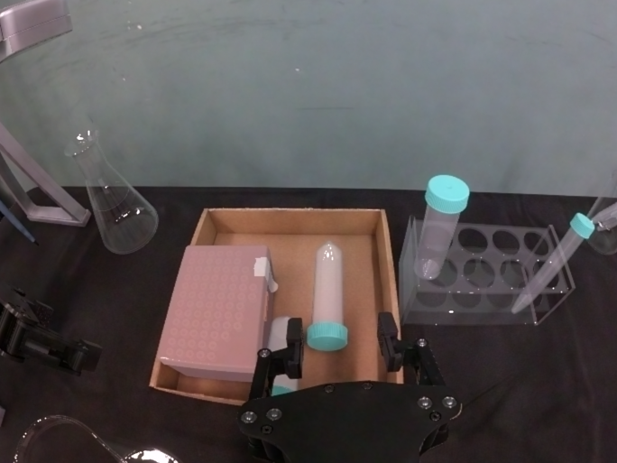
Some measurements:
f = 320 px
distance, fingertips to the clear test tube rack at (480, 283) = 16.9cm.
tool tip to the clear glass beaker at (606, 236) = 37.7cm.
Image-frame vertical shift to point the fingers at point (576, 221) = Up.
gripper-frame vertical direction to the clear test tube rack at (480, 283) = Down.
